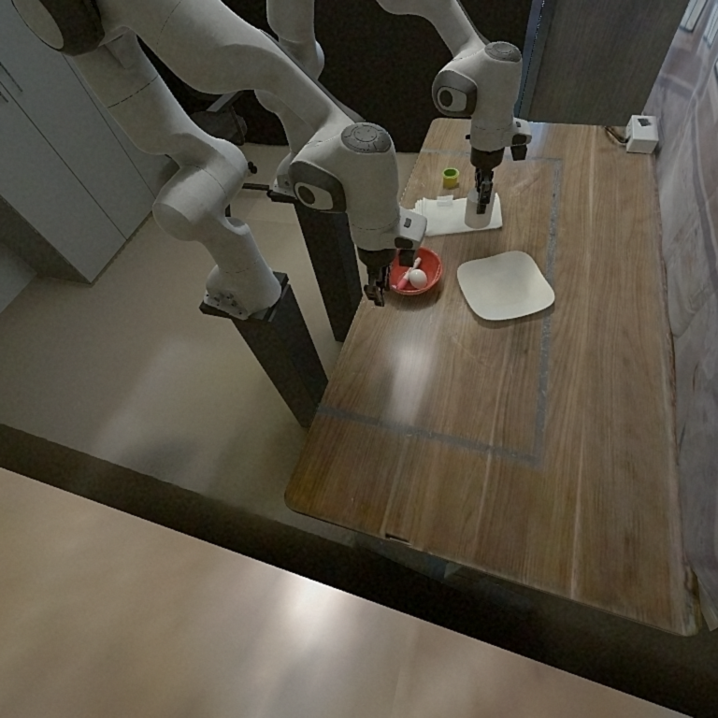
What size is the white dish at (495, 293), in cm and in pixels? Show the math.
Physical span ≈ 21.3 cm
Edge pixels: (464, 296), (543, 277)
Span in pixels = √((543 - 464)² + (296 - 277)²) = 81 px
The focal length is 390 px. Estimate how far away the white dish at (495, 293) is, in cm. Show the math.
Distance from the camera = focal length · physical span / span in pixels = 390 · 21.3 / 81 = 102.6 cm
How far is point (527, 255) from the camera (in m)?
1.05
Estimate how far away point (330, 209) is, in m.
0.62
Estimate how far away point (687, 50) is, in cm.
115.0
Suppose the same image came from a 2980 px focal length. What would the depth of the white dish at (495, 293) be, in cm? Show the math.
Distance from the camera = focal length · physical span / span in pixels = 2980 · 21.3 / 81 = 783.6 cm
